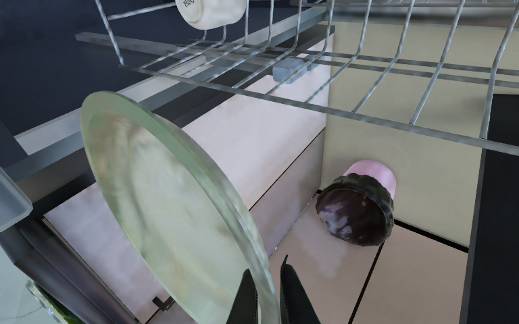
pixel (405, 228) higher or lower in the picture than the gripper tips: higher
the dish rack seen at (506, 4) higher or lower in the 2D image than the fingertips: higher
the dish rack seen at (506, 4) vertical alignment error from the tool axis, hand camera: 9.3 centimeters up
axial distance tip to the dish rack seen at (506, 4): 31.3 centimeters
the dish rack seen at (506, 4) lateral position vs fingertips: 29.8 centimeters right
